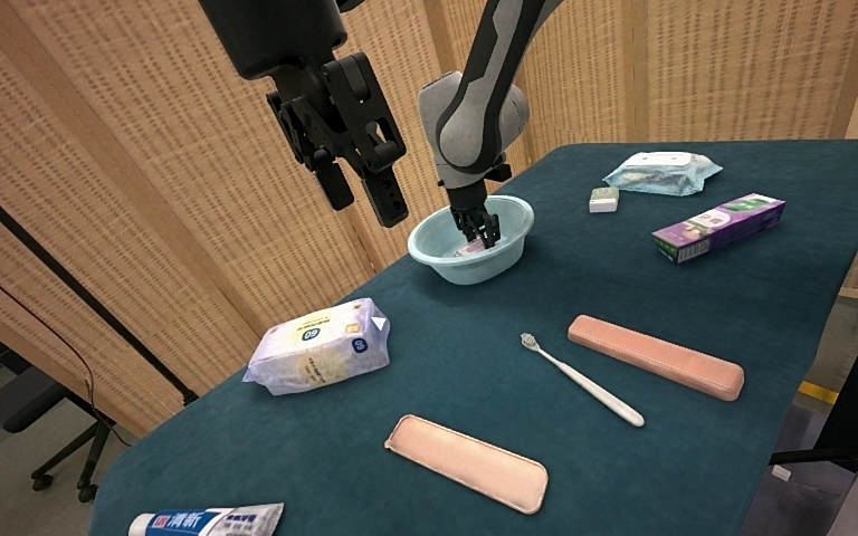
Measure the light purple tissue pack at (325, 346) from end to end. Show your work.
Actual size ≈ 26.4 cm
Edge pixels: (245, 372), (389, 326)
Size in the image = sqrt((389 - 245)^2 + (372 - 326)^2) = 151 px
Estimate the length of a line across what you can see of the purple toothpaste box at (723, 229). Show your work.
Actual size ≈ 6.5 cm
Edge pixels: (715, 208), (729, 244)
Size in the image = sqrt((729 - 715)^2 + (244 - 208)^2) = 39 px
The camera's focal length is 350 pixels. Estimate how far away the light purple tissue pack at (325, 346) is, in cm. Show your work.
Distance = focal length * actual size / size in the image = 350 * 26.4 / 151 = 61.2 cm
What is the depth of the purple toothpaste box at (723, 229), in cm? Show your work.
Distance = focal length * actual size / size in the image = 350 * 6.5 / 39 = 58.3 cm
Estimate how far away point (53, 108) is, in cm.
88.3
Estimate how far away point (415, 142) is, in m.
1.249
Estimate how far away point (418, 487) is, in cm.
40.8
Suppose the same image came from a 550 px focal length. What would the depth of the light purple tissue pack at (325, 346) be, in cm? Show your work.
Distance = focal length * actual size / size in the image = 550 * 26.4 / 151 = 96.2 cm
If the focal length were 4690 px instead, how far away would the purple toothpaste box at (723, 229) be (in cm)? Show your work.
Distance = focal length * actual size / size in the image = 4690 * 6.5 / 39 = 781.7 cm
